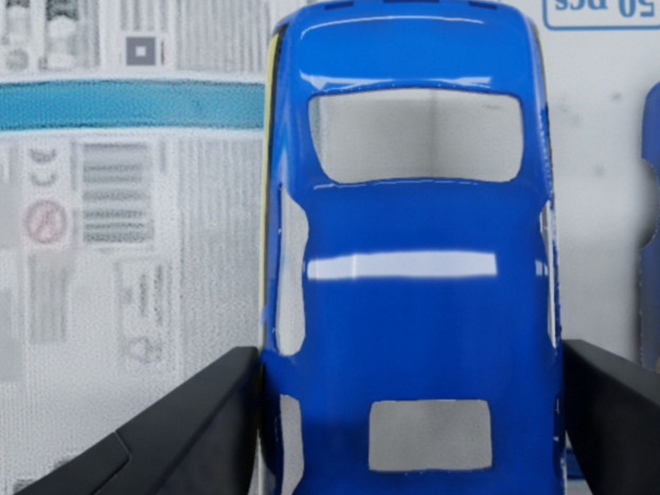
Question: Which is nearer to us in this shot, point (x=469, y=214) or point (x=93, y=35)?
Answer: point (x=469, y=214)

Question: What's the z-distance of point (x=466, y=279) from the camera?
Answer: I'd say 3.2 in.

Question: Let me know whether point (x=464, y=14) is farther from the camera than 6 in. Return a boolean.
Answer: false

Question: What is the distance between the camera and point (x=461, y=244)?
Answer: Point (x=461, y=244) sits about 3.3 in away.

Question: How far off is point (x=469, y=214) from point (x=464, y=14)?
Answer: Best guess: 1.4 in.

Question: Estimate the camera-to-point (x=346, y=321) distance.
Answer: 3.2 in.

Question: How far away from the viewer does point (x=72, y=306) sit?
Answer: Point (x=72, y=306) sits about 6.2 in away.

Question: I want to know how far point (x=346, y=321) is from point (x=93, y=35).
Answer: 4.5 in

